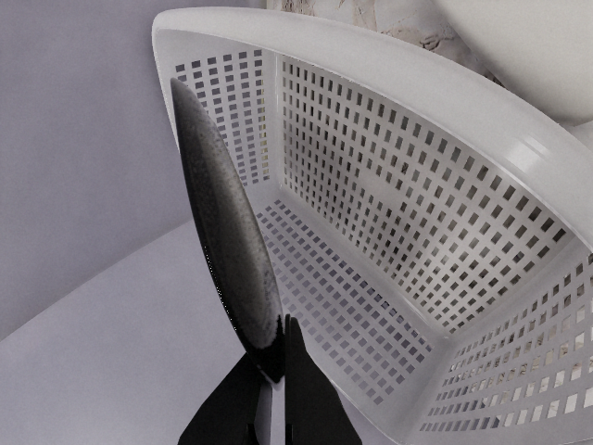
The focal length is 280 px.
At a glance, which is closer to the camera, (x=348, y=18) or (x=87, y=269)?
(x=348, y=18)

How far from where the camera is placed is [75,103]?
181 millimetres

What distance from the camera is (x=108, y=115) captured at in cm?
21.4

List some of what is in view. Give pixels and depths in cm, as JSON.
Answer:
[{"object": "white rectangular basket", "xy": [464, 119], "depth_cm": 4.3}]

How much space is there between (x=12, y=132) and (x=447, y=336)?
1.469 ft

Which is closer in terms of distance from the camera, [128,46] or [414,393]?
[128,46]

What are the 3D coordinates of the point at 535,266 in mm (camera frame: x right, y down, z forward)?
(147, 27, 128)

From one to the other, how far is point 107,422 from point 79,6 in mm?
428

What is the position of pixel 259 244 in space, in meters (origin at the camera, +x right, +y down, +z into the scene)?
(-0.013, 0.008, 0.100)

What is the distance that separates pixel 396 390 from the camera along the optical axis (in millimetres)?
215

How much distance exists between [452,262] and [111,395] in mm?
395

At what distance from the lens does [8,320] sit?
0.805 feet

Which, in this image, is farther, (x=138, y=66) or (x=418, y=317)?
(x=418, y=317)

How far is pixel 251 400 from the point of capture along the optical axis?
0.08 m

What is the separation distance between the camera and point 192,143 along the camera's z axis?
86 mm

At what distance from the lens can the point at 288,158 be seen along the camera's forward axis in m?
0.31

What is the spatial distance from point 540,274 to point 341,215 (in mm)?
192

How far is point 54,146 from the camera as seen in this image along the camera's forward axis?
0.19 meters
